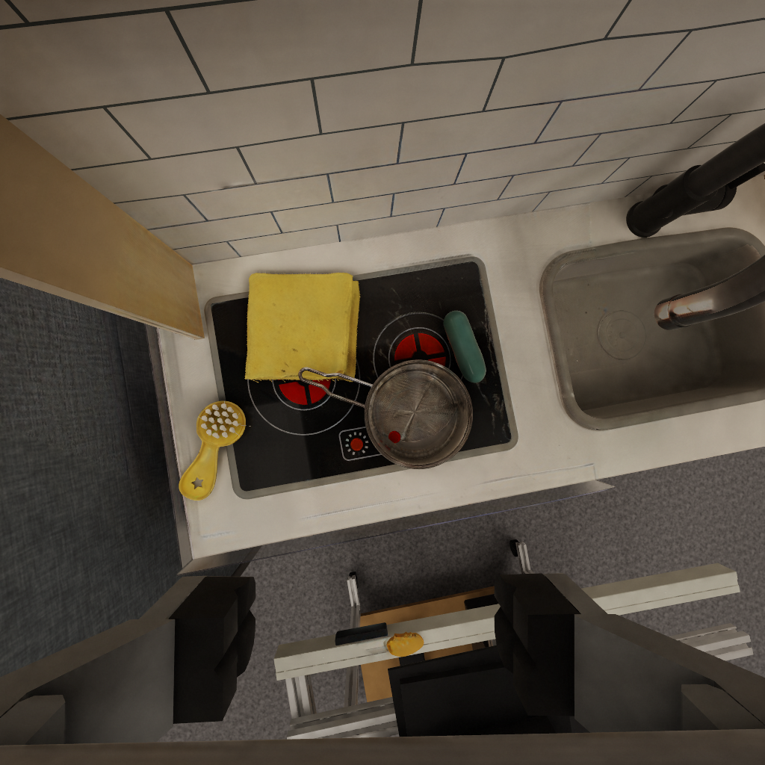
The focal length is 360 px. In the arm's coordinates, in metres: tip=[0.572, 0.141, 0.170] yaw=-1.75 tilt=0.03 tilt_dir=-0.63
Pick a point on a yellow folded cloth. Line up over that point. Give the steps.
Yellow folded cloth: at (312, 308)
Where the gripper would land: (369, 445)
Gap right in the image ≈ -0.055 m
Gap up in the image ≈ 0.130 m
Image right, in the arm's axes = (cos(yaw), sin(yaw)) = (cos(-1.75), sin(-1.75)) = (-0.178, -0.984)
Image up, in the arm's axes = (-sin(yaw), cos(yaw)) = (0.984, -0.178)
Move = gap right * image right + gap up * image up = -0.055 * (-0.178, -0.984) + 0.130 * (0.984, -0.178) = (0.138, 0.031) m
Target = tip + move = (0.572, 0.141) + (0.138, 0.031) = (0.710, 0.172) m
Distance to move = sqrt(0.138^2 + 0.031^2) = 0.141 m
Already lined up (within 0.02 m)? 0.141 >= 0.02, so no
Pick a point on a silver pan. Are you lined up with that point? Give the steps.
Silver pan: at (427, 432)
Where the gripper would land: (369, 445)
Gap right in the image ≈ 0.056 m
Gap up in the image ≈ 0.012 m
Image right, in the arm's axes = (cos(yaw), sin(yaw)) = (cos(-1.75), sin(-1.75)) = (-0.178, -0.984)
Image up, in the arm's axes = (-sin(yaw), cos(yaw)) = (0.984, -0.178)
Move = gap right * image right + gap up * image up = 0.056 * (-0.178, -0.984) + 0.012 * (0.984, -0.178) = (0.002, -0.057) m
Target = tip + move = (0.572, 0.141) + (0.002, -0.057) = (0.574, 0.084) m
Distance to move = sqrt(0.002^2 + (-0.057)^2) = 0.057 m
Lined up (within 0.02 m)? 0.057 >= 0.02, so no
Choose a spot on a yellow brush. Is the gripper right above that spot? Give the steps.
Yellow brush: at (213, 426)
Where the gripper would land: (369, 445)
Gap right in the image ≈ -0.136 m
Gap up in the image ≈ 0.020 m
Image right, in the arm's axes = (cos(yaw), sin(yaw)) = (cos(-1.75), sin(-1.75)) = (-0.178, -0.984)
Image up, in the arm's axes = (-sin(yaw), cos(yaw)) = (0.984, -0.178)
Move = gap right * image right + gap up * image up = -0.136 * (-0.178, -0.984) + 0.020 * (0.984, -0.178) = (0.044, 0.130) m
Target = tip + move = (0.572, 0.141) + (0.044, 0.130) = (0.616, 0.271) m
Distance to move = sqrt(0.044^2 + 0.130^2) = 0.137 m
Lined up (within 0.02 m)? 0.137 >= 0.02, so no
